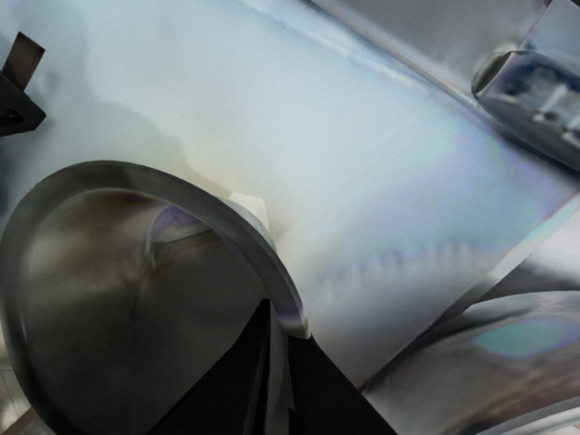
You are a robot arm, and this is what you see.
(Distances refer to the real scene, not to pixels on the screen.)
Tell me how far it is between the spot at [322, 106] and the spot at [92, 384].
I get 186 millimetres.

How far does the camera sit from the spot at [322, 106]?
About 162 millimetres from the camera.

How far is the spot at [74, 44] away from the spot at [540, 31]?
It's about 273 millimetres.

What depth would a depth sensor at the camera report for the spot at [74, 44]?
About 160 millimetres.

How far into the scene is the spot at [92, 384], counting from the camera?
I'd estimate 109 millimetres.

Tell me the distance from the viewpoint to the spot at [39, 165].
It's 182 millimetres away.

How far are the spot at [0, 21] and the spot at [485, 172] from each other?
333 millimetres or so.

